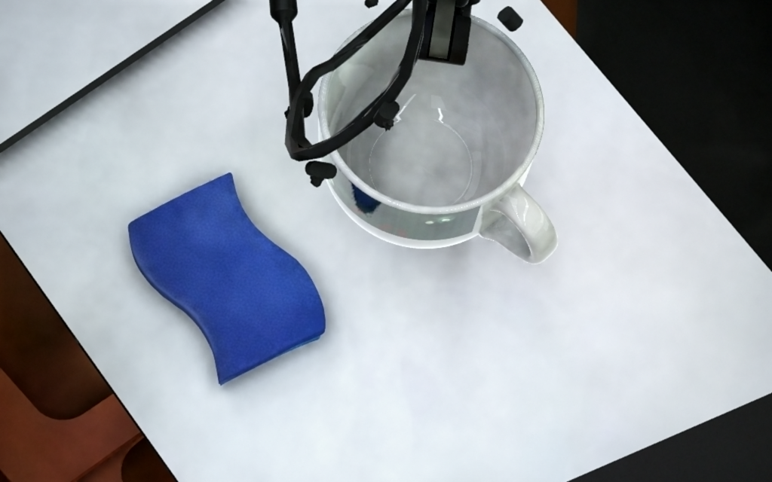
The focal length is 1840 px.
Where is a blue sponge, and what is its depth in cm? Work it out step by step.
Pixel: (203, 257)
Opposite edges: (172, 198), (281, 354)
Span in pixels = sqrt((281 - 172)^2 + (354 - 198)^2) = 190 px
True span: about 11.4 cm
Distance = focal length * true span / span in pixels = 1840 * 11.4 / 190 = 110.4 cm
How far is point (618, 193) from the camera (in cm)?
110.9
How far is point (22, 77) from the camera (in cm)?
109.7
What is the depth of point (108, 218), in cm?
108.2
